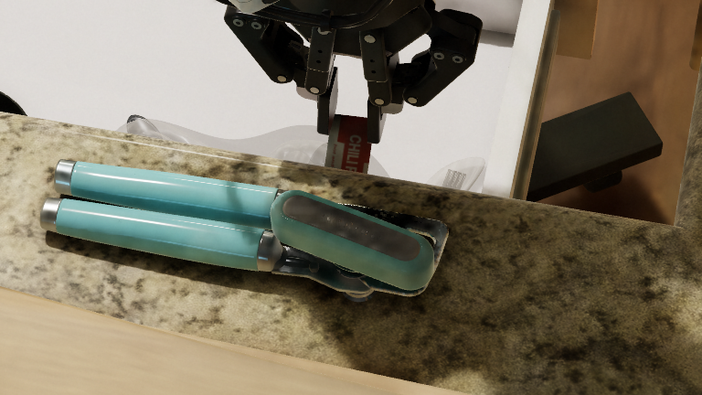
Width of the teal utensil greater than 0.03 meters?
[A] Yes
[B] No

A

What depth does the camera see the teal utensil at?
[A] 1.34 meters
[B] 2.75 meters
[C] 1.92 meters
[D] 3.94 meters

A

